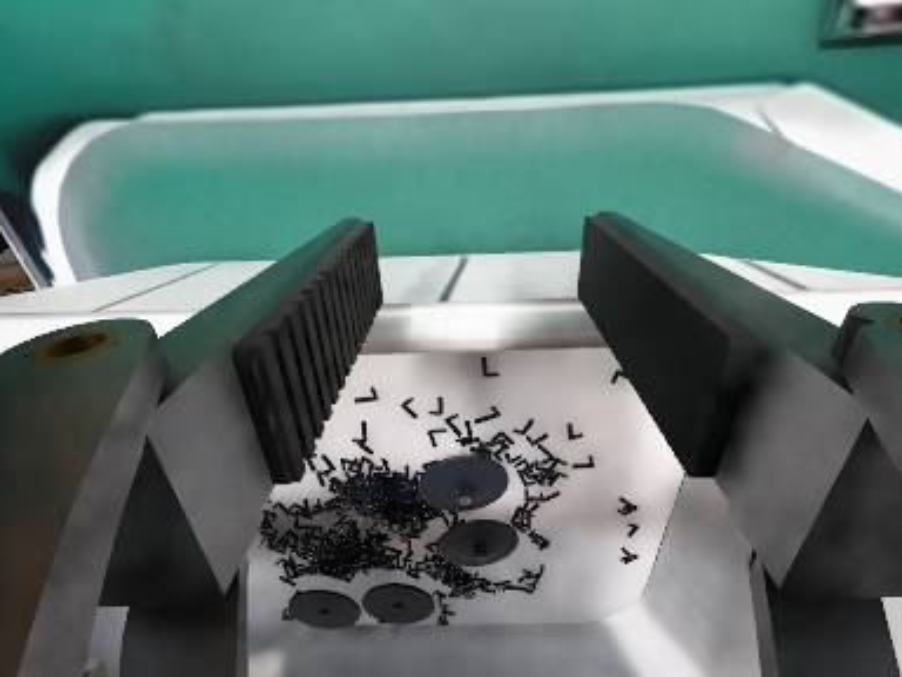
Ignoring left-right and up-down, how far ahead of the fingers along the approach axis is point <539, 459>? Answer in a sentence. The axial distance from the jaws to point <539, 459> is 11.6 cm.
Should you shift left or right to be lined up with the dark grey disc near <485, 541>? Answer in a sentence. To center on the dark grey disc near <485, 541>, the arm must translate right.
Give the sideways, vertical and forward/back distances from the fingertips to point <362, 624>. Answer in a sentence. Getting the fingertips onto point <362, 624> requires moving 10.5 cm left, 40.7 cm down and 13.2 cm forward.
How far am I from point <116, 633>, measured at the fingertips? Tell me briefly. Distance from the fingertips to point <116, 633>: 33.8 cm.
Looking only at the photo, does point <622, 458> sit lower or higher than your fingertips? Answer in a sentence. In the photo, point <622, 458> appears lower than the fingertips.
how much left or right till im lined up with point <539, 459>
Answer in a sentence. The left-right offset of point <539, 459> with respect to the end effector is 4.6 cm right.
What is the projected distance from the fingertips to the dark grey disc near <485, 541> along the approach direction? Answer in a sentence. The axial distance from the jaws to the dark grey disc near <485, 541> is 11.4 cm.
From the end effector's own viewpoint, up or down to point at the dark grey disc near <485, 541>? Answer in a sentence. Per the wrist feed, pointing the jaws at the dark grey disc near <485, 541> needs a move down.
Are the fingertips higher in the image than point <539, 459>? Yes.
